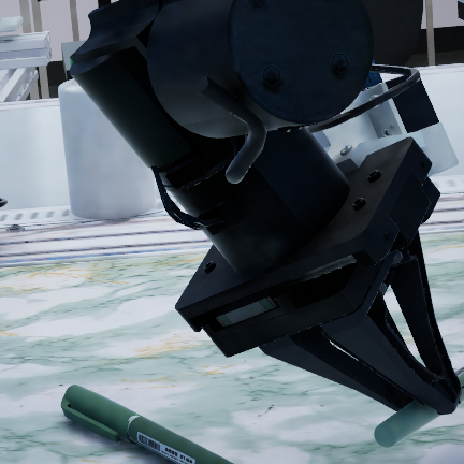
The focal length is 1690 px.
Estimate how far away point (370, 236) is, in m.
0.616
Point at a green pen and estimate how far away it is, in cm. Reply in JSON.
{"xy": [406, 416], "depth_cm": 67.2}
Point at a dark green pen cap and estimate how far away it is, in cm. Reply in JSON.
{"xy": [95, 405], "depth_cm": 77.0}
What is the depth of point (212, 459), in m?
0.698
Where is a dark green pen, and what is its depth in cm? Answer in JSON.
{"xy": [141, 432], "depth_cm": 73.8}
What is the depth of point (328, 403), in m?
0.776
